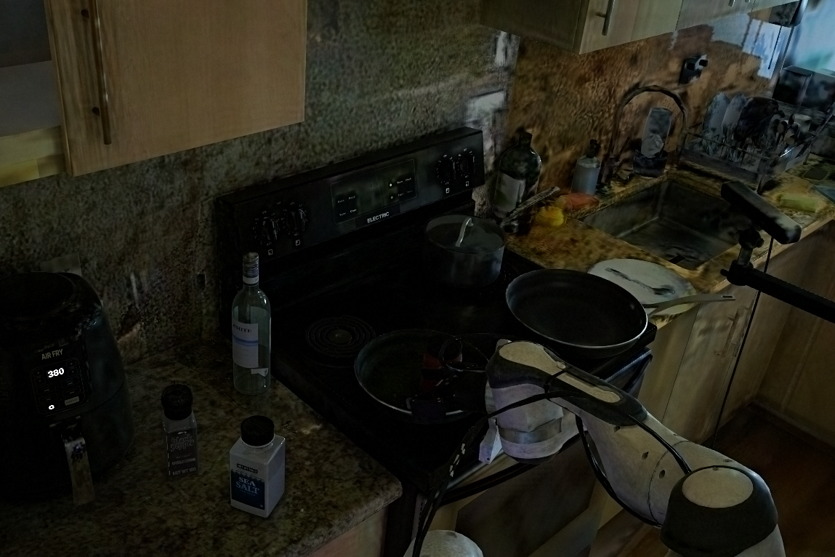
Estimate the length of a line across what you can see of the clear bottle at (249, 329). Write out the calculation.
True size ≈ 7.5 cm
Edge pixels: (231, 329), (270, 329)
Size in pixels = 270 − 231 = 39 px
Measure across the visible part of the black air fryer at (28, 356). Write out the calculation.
True size ≈ 25.4 cm
Edge pixels: (1, 278), (51, 422)
Size in pixels = √((51 − 1)² + (422 − 278)²) = 152 px
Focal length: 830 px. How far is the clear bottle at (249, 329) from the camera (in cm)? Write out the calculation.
Depth = focal length × true size / size in pixels = 830 × 7.5 / 39 = 159.6 cm
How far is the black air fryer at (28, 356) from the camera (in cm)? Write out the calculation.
Depth = focal length × true size / size in pixels = 830 × 25.4 / 152 = 138.7 cm
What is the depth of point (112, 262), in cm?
159.9
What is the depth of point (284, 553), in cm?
134.9
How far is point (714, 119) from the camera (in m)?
2.890
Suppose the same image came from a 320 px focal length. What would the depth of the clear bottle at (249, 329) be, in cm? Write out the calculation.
Depth = focal length × true size / size in pixels = 320 × 7.5 / 39 = 61.5 cm
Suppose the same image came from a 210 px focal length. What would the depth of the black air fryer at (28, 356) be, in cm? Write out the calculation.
Depth = focal length × true size / size in pixels = 210 × 25.4 / 152 = 35.1 cm
